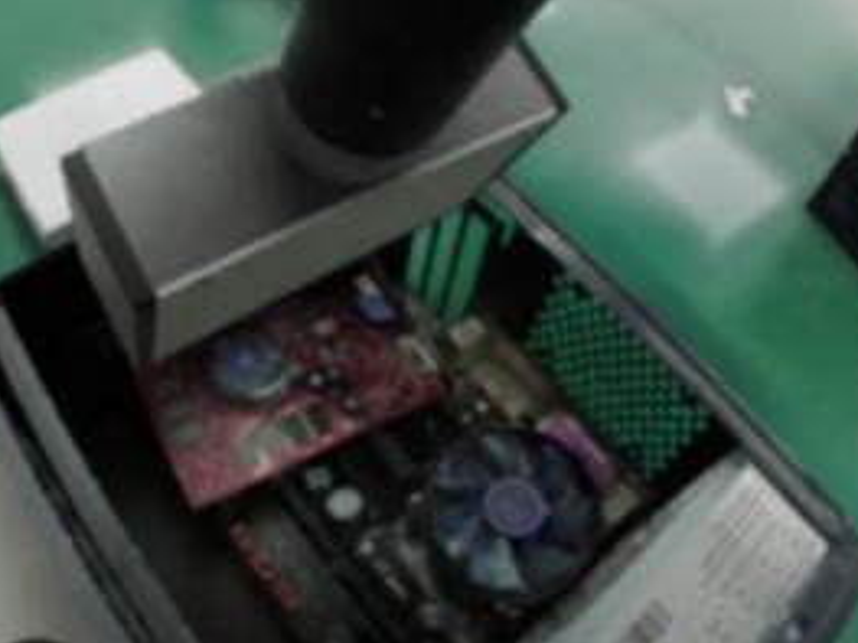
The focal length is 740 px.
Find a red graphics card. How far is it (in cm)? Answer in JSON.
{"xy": [275, 416], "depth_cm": 41.3}
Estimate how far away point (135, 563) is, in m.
0.244
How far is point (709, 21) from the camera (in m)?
0.825
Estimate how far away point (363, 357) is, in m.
0.441
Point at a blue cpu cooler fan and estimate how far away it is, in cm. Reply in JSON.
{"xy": [520, 553], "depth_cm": 36.1}
